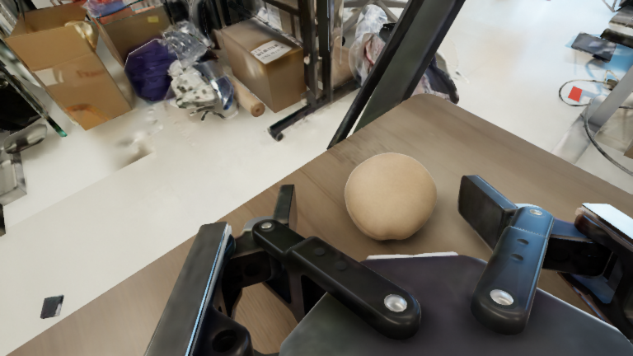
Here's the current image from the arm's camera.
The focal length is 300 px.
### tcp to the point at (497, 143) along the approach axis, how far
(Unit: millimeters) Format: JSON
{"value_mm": 59}

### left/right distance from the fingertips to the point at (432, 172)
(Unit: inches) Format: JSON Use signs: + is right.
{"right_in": 1.9}

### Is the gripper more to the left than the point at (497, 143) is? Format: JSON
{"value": true}

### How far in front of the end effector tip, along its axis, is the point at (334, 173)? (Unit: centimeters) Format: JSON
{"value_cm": 4.1}

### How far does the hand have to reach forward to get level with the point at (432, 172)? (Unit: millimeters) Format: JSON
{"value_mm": 37}

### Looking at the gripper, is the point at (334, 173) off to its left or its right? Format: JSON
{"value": "left"}

